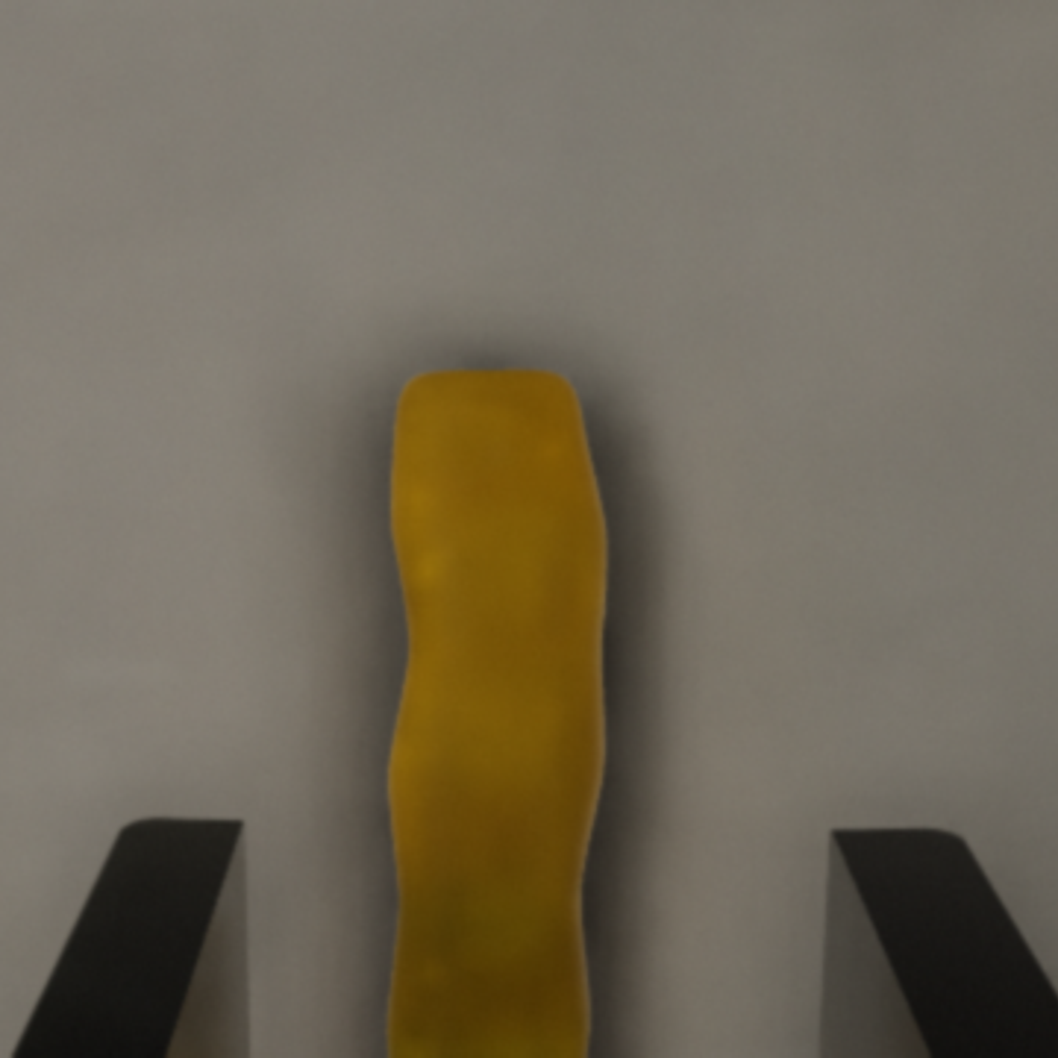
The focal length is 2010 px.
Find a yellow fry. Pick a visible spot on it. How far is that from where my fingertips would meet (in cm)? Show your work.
Where the fingertips would meet: pixel (539, 986), depth ≈ 11.5 cm
Yellow fry: pixel (486, 451), depth ≈ 13.2 cm
Forward = object depth - fingertip depth = 13.2 - 11.5 = 1.7 cm
Right of the fingertips ≈ -0.3 cm
Down from the fingertips ≈ -3.1 cm
Total distance = √(forward² + right² + down²) = √(1.7² + (-0.3)² + (-3.1)²) = 3.5 cm
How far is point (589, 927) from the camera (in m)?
0.141
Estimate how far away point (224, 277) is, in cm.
14.6
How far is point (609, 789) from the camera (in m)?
0.142
